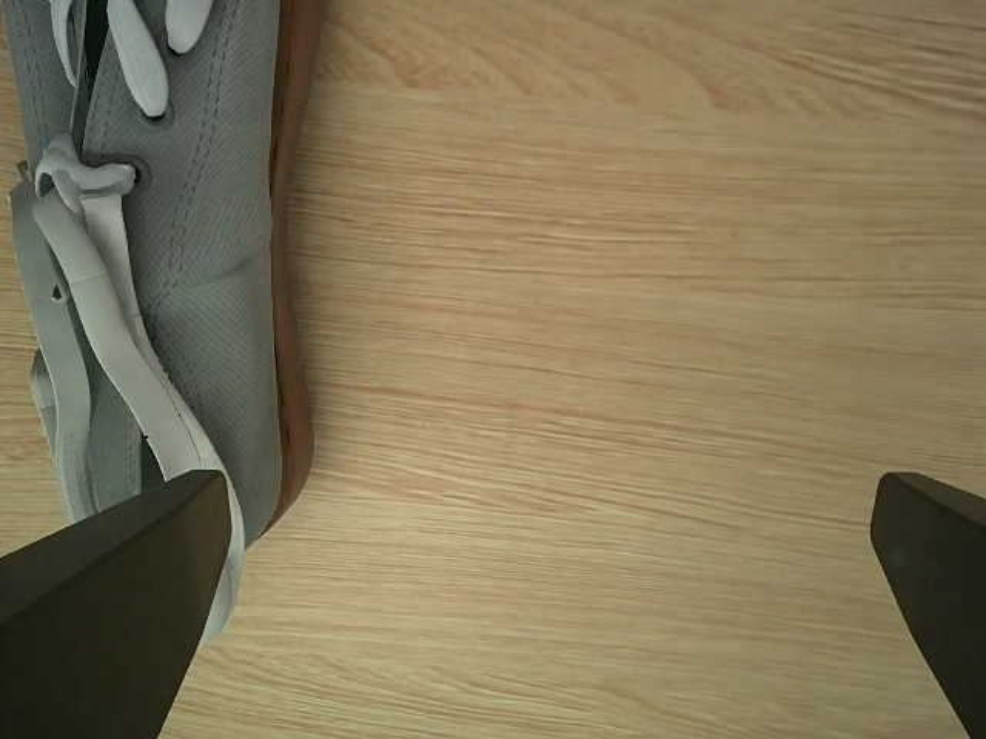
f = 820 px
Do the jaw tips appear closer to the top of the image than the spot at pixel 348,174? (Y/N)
N
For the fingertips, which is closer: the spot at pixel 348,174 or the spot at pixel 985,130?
The spot at pixel 348,174
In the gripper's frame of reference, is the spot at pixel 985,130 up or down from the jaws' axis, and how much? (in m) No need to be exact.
Up: 0.04 metres
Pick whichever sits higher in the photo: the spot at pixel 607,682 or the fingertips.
The fingertips
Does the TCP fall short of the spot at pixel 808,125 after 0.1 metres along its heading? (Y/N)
Y
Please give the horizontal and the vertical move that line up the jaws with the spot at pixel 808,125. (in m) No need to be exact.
Right: 0.09 metres, up: 0.04 metres
